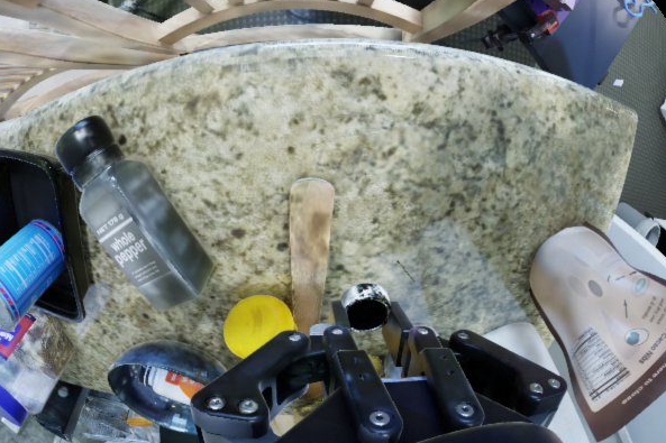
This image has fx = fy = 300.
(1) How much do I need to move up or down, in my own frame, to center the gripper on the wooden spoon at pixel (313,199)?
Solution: Should be 0.061 metres up.
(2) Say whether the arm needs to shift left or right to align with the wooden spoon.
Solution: It's left for the wooden spoon.
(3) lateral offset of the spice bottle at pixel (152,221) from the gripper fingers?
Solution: Estimate: 0.151 metres left.
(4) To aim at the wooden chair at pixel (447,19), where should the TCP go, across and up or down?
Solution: 0.135 metres right and 0.291 metres up, then it's aligned.
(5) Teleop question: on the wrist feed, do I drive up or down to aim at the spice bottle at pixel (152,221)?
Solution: Move up in the image.
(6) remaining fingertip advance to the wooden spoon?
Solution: 0.081 metres.
